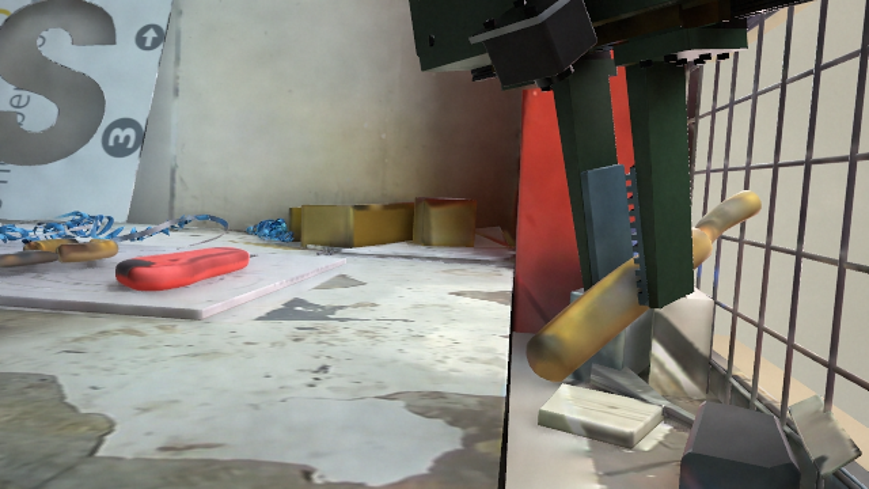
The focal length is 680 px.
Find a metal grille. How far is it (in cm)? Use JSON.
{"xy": [857, 120], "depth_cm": 32.2}
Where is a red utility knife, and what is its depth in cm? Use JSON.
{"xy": [177, 272], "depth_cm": 46.2}
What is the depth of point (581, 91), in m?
0.24
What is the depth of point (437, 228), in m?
0.85
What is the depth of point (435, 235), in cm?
85.3
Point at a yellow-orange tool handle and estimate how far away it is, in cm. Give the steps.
Position in the image: (594, 307)
Edge pixels: (574, 300), (609, 342)
Size in the image = √((609 − 574)² + (342 − 300)²) = 55 px
Real size ≈ 1.7 cm
Distance from the camera = focal length × real size ÷ size in the image = 680 × 1.7 ÷ 55 = 21.0 cm
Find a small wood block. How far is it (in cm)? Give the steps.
Position in the image: (561, 409)
Edge pixels: (543, 405), (654, 428)
Size in the image = √((654 − 543)² + (428 − 405)²) = 113 px
Real size ≈ 7.2 cm
Distance from the camera = focal length × real size ÷ size in the image = 680 × 7.2 ÷ 113 = 43.3 cm
